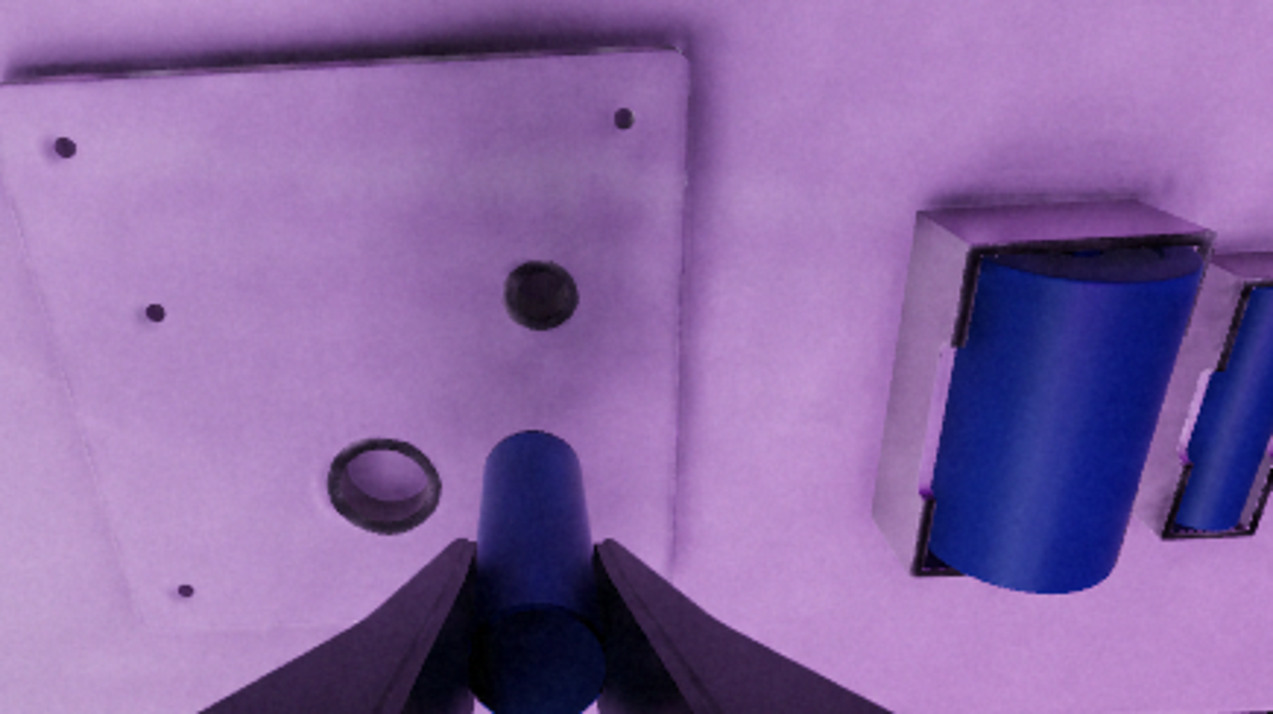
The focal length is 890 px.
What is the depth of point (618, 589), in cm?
8.4
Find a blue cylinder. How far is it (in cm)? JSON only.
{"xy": [525, 665], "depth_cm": 9.5}
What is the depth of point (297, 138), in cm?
14.2
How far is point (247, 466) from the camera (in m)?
0.169
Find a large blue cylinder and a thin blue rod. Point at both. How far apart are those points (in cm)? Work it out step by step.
Large blue cylinder: at (1022, 498), depth ≈ 14.8 cm
Thin blue rod: at (1248, 411), depth ≈ 16.0 cm
Offset across the image ≈ 5.0 cm
Depth offset = 16.0 - 14.8 = 1.2 cm
Distance = √(offset across the image² + depth offset²) = √(5.0² + 1.2²) = 5.1 cm
